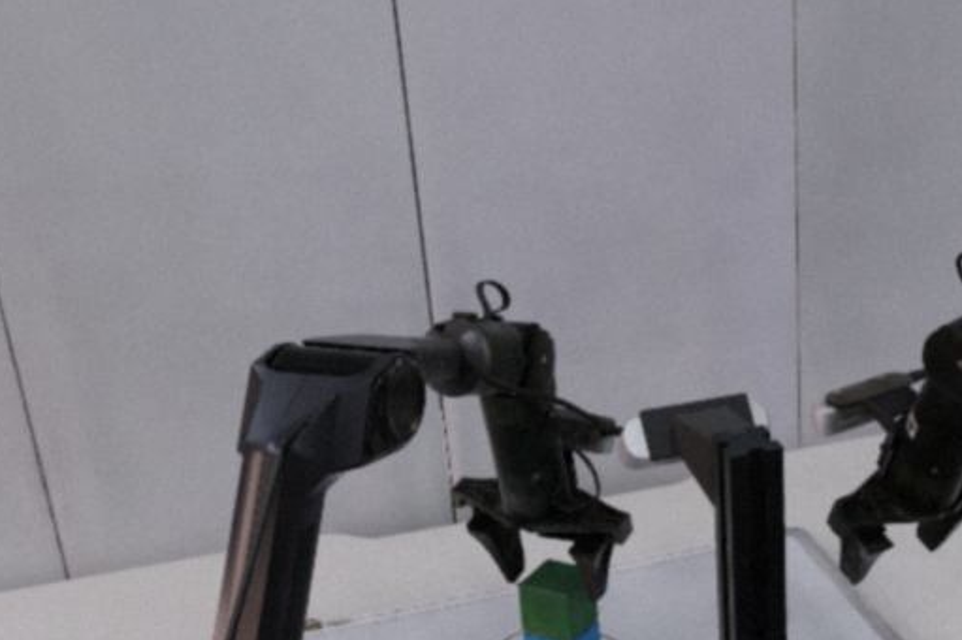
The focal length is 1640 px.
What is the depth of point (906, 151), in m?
1.787
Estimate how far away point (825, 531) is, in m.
1.715
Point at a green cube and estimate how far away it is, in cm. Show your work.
Pixel: (554, 607)
Opposite edges: (548, 639), (567, 563)
Size in the image = √((567 − 548)² + (639 − 563)²) = 78 px
Actual size ≈ 6.9 cm
Depth = focal length × actual size / size in the image = 1640 × 6.9 / 78 = 145.1 cm
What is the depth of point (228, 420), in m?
1.684
